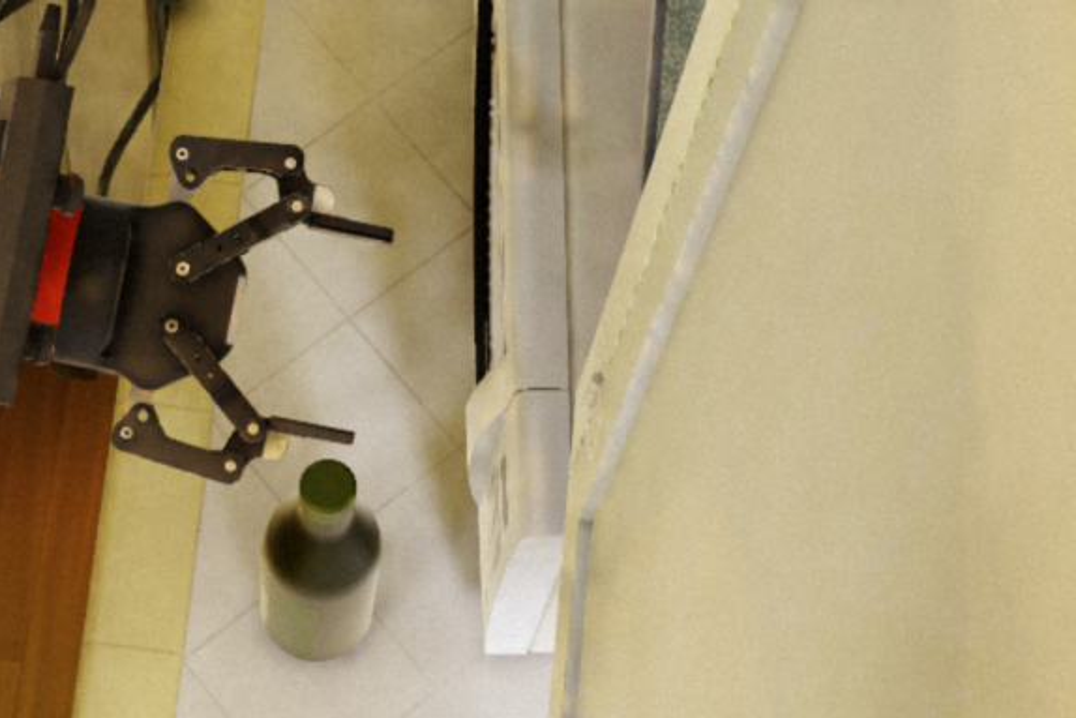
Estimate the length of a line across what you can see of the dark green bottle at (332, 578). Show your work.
Physical span ≈ 6.5 cm
Edge pixels: (260, 569), (376, 584)
Span in pixels = √((376 − 260)² + (584 − 569)²) = 117 px
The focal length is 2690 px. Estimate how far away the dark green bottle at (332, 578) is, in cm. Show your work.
Distance = focal length × physical span ÷ span in pixels = 2690 × 6.5 ÷ 117 = 149.4 cm
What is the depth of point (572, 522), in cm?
124.2
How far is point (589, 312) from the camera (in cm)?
141.0
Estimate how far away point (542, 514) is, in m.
1.371
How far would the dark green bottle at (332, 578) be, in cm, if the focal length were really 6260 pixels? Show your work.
Distance = focal length × physical span ÷ span in pixels = 6260 × 6.5 ÷ 117 = 347.8 cm
